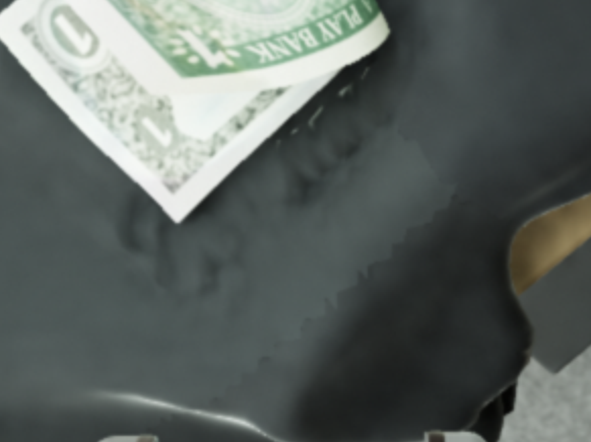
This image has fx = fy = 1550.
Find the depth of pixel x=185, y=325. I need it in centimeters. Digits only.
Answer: 40.1
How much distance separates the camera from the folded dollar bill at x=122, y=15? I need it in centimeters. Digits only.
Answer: 34.8
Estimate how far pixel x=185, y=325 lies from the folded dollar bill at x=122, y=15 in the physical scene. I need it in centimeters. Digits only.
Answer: 9.1
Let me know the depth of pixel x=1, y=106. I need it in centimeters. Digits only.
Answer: 39.8
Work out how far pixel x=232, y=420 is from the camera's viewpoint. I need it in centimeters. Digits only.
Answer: 42.3
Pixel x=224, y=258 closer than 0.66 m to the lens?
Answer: yes
